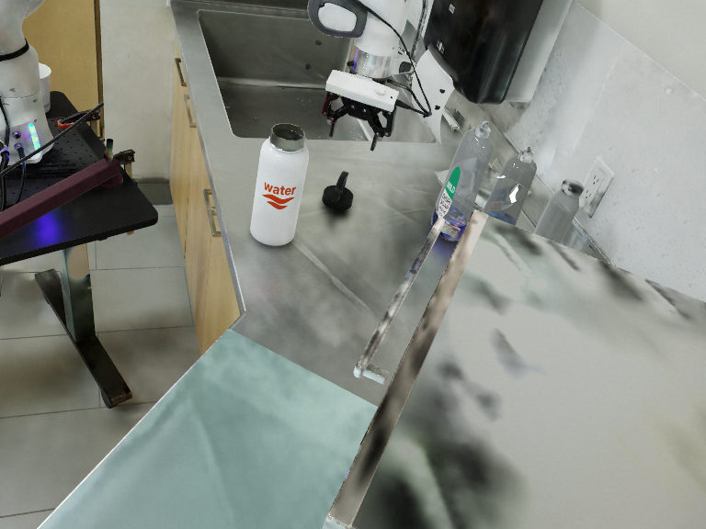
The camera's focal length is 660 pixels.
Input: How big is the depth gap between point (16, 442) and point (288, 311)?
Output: 62 cm behind.
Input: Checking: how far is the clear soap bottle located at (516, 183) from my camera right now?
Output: Depth: 135 cm.
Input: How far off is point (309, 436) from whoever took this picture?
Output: Approximately 100 cm.
